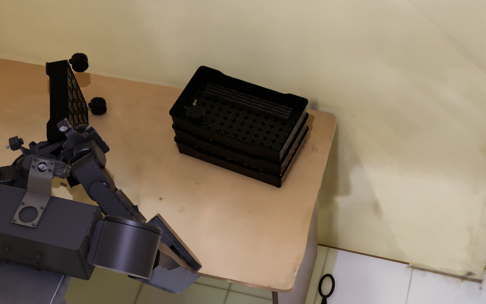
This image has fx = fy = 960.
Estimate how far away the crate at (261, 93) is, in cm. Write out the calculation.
Real size: about 33.6 cm
Opposite edges: (182, 92), (296, 132)
Apparent size = sqrt((296 - 182)^2 + (132 - 92)^2) = 121 px
Depth = focal length * real size / apparent size = 960 * 33.6 / 121 = 266.6 cm
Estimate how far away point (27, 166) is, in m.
1.967
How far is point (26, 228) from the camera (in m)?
1.919
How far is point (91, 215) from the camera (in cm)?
192.9
